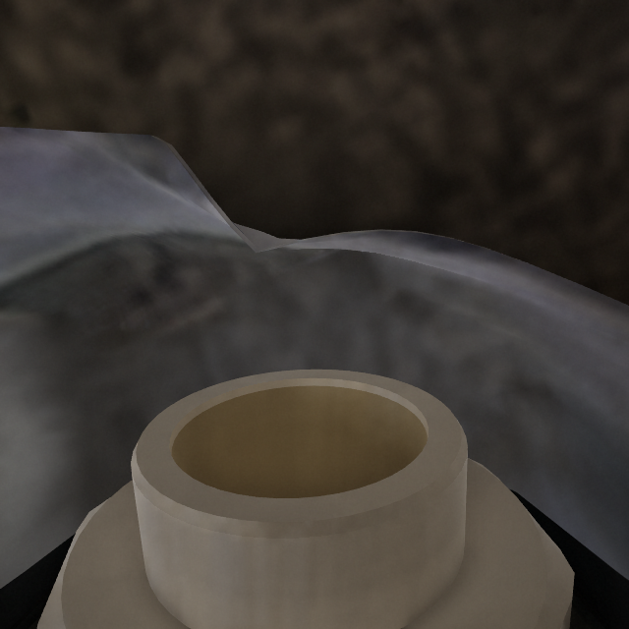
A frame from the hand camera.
Give the depth of pixel column 269, row 380 relative to the camera. [cm] Roughly is fine. Leave out the unit. 8
What's the z-distance of pixel column 259, row 420 from the camera, in cm? Roughly is fine. Leave out the unit. 8
How far off is pixel column 59, row 551 from whoever took this picture, in cm? Roughly is fine. Leave out the unit. 8
Is pixel column 351, row 623 more distant from the camera than 3 cm? (Y/N) Y
